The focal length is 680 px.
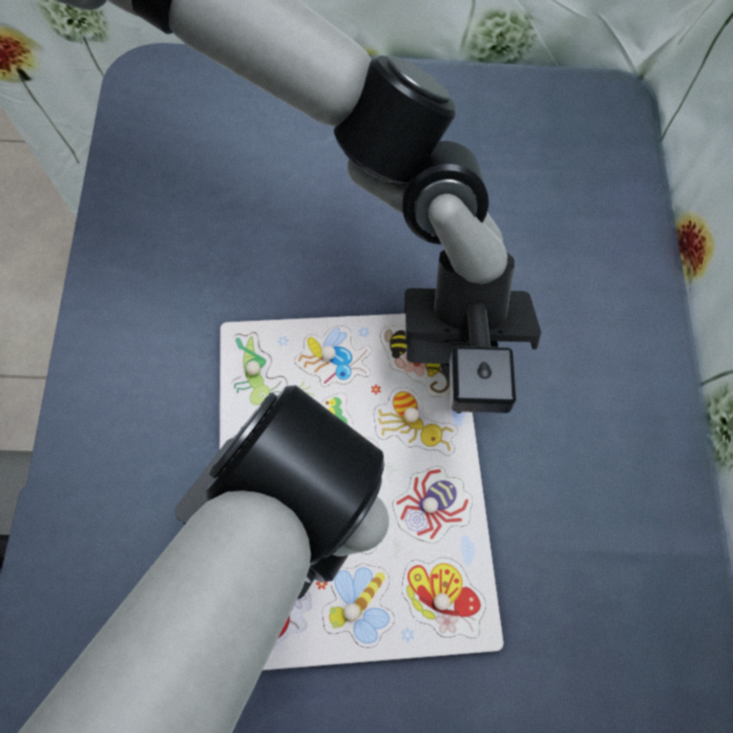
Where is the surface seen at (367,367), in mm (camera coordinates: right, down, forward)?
(1, 1, 614)

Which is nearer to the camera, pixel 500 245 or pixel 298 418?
pixel 298 418

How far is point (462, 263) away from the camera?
47.3cm

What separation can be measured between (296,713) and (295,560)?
313 mm

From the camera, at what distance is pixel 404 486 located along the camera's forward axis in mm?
573

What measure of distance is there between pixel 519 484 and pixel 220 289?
0.328 m

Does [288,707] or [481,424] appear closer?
[288,707]

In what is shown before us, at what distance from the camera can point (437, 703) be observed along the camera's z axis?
51.7 cm

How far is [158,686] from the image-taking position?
0.702 feet

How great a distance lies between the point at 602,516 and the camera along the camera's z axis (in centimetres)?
57.4

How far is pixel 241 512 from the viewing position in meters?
0.262

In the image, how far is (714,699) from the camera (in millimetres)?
523

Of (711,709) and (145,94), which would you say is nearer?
(711,709)

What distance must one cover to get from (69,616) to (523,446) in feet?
1.304

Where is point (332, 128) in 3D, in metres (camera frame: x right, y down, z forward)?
(-0.036, -0.254, 0.724)

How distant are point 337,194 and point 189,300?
0.185 metres

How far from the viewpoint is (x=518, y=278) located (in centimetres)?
65.9
